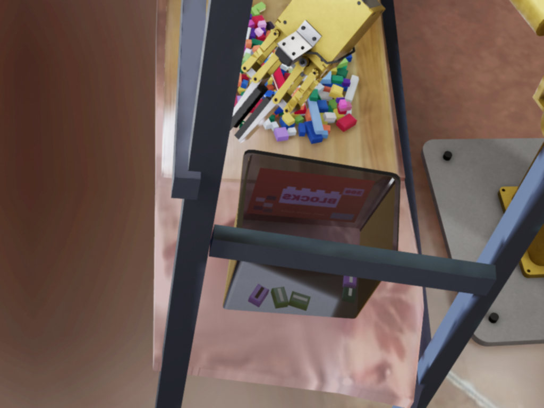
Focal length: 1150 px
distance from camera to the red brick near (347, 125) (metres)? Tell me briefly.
1.60 metres, roughly.
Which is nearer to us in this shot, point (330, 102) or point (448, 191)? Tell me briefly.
Point (330, 102), by the look of it.
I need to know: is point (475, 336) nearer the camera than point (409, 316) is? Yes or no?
No
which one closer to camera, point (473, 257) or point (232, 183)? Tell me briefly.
Point (232, 183), by the look of it.
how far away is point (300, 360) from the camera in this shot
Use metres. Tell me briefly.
Roughly 1.40 metres from the viewpoint.
